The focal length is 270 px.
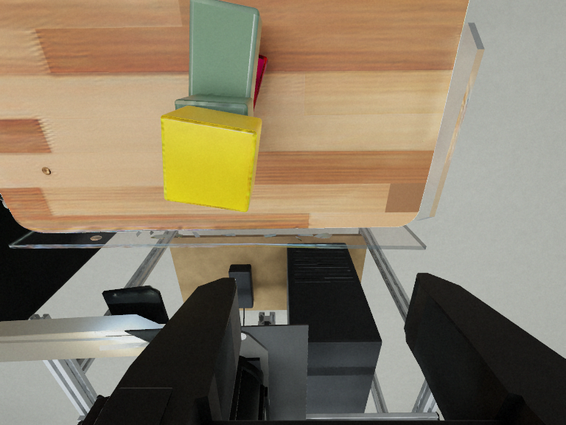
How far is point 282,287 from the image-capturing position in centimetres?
79.3

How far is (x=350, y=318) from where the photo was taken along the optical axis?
49.5 cm

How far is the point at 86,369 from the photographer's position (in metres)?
0.39

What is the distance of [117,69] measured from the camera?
0.20 meters

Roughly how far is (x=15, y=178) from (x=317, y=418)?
0.48 meters

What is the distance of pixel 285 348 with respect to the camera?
0.28 m

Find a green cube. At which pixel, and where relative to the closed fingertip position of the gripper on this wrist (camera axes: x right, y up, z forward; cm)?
[245, 107], offset (-2.8, 7.0, 1.8)

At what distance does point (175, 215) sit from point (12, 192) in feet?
0.49

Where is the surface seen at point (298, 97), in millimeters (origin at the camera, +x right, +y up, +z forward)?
(12, 91, 211)

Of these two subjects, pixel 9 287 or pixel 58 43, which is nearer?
pixel 58 43

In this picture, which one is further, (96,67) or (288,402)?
(288,402)

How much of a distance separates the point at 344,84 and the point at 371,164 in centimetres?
7.1

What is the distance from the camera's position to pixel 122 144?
22.7 cm

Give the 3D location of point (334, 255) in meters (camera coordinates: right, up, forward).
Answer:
(0.128, -0.108, 0.664)

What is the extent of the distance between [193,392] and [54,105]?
263 mm

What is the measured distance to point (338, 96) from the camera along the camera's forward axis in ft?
0.69

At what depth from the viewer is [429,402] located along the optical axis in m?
0.39

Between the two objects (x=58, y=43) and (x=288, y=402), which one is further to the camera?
(x=288, y=402)
